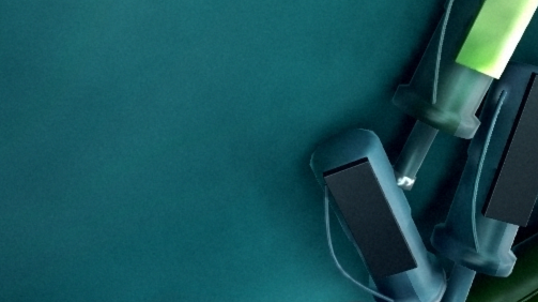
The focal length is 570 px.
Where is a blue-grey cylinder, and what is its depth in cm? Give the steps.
Position in the image: (397, 241)
Edges: (330, 254), (410, 215)
Apparent size = sqrt((410 - 330)^2 + (254 - 215)^2) = 89 px
Physical size: about 3.2 cm
Depth = focal length * physical size / apparent size = 570 * 3.2 / 89 = 20.5 cm
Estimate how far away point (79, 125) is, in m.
0.192
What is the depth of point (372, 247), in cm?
20.1
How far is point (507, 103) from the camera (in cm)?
19.7
